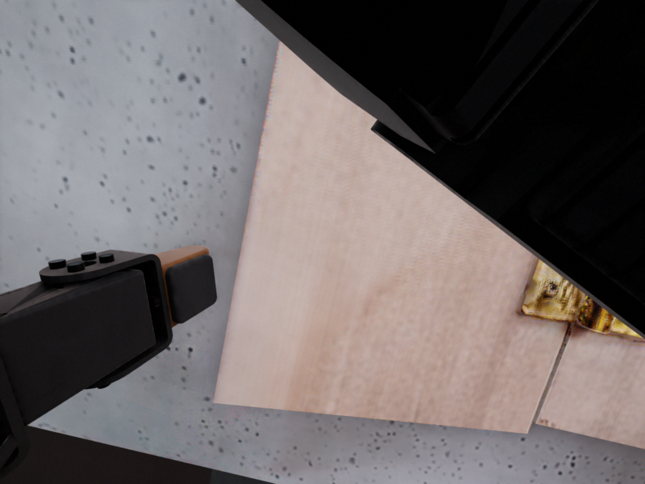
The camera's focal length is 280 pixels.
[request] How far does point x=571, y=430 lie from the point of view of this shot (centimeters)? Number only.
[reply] 15.6
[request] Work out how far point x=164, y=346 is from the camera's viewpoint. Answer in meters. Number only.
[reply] 0.102
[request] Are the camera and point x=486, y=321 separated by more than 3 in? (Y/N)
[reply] Y
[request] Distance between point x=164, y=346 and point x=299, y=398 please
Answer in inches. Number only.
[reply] 2.6
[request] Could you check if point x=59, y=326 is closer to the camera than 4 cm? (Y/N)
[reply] N
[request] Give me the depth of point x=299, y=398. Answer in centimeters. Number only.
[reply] 13.3
